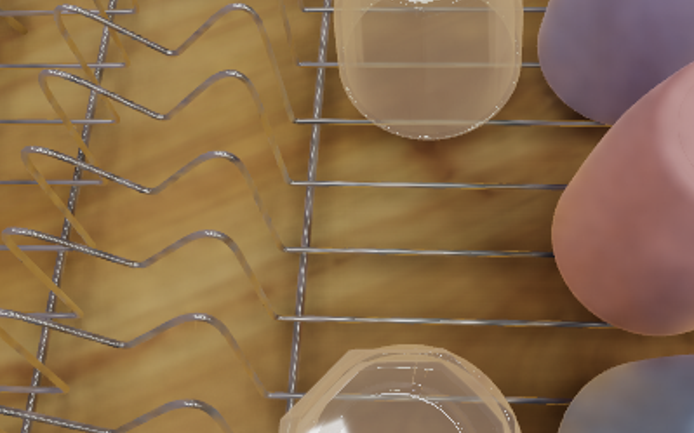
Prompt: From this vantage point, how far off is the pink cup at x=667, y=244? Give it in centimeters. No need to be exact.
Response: 20 centimeters.

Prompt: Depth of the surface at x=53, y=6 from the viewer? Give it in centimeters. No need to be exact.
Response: 39 centimeters.

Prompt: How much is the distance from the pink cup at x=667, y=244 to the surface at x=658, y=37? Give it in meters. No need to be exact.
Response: 0.08 meters.

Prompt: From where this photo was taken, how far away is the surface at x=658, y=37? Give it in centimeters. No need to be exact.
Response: 24 centimeters.

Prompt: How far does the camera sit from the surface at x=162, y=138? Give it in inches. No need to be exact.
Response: 14 inches.

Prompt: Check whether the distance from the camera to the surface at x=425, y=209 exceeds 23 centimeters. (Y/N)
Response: Y.

